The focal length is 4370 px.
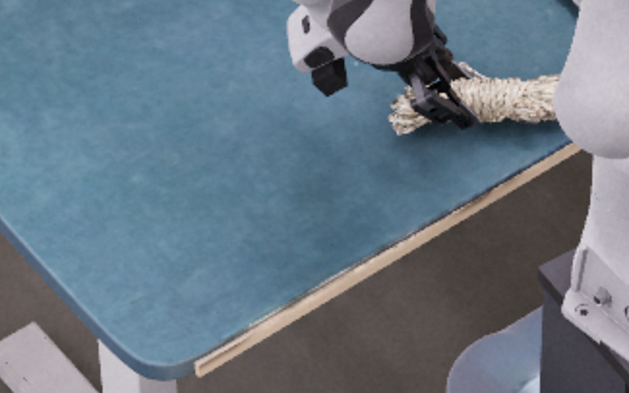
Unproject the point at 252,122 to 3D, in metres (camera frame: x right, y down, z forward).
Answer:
(-0.062, -0.074, 4.392)

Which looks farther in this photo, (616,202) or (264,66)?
(264,66)

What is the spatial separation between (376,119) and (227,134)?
151 millimetres

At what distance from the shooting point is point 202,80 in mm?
4429

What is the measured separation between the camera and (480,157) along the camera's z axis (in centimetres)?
435.7

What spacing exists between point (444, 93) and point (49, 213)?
1.344ft

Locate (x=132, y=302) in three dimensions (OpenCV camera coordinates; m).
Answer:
(-0.177, 0.103, 4.248)

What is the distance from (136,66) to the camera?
444.2 cm

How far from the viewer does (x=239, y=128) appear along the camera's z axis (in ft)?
14.393

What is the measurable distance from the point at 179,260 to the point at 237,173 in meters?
0.124

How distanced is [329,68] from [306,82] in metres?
0.180

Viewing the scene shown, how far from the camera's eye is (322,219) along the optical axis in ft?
14.141

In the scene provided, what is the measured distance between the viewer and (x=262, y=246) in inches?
168.88

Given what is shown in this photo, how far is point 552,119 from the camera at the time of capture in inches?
171.70

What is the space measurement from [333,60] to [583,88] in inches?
16.35

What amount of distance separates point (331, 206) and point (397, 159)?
88mm

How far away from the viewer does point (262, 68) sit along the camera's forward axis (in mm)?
4437

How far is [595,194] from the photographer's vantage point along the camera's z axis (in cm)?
413.0

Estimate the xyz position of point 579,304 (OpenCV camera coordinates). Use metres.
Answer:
(0.255, 0.104, 4.211)
